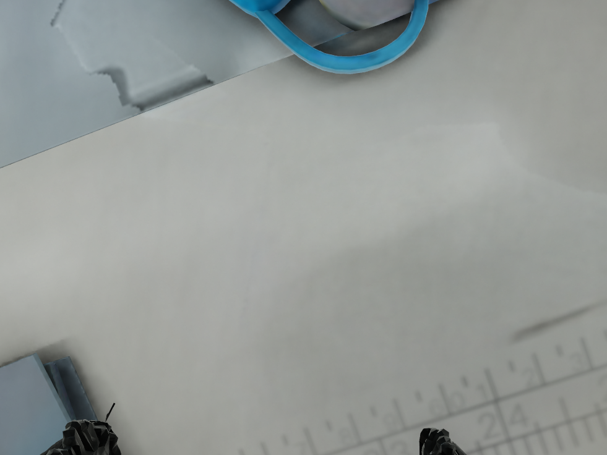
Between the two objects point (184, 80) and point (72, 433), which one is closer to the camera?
point (72, 433)

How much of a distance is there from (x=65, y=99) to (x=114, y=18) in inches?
0.77

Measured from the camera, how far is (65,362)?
0.489 feet

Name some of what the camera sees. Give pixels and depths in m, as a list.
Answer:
- grey-blue fabric rectangle (49, 366): 0.144 m

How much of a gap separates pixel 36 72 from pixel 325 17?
0.201 ft

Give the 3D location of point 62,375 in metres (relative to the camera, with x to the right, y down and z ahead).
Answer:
(-0.053, 0.032, 0.150)

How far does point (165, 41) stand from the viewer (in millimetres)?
140

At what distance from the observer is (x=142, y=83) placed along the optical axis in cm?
14.1

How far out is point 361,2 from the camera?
4.86 inches

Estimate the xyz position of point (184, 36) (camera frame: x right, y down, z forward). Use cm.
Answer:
(-2.4, -3.9, 13.9)

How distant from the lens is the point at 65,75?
0.467 ft

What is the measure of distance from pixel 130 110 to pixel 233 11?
1.16 inches

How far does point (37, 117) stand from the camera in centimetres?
14.4

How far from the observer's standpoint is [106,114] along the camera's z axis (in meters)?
0.14

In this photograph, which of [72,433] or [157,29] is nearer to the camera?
[72,433]

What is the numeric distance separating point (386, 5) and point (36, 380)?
0.338 ft

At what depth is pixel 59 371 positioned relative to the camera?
0.486 feet
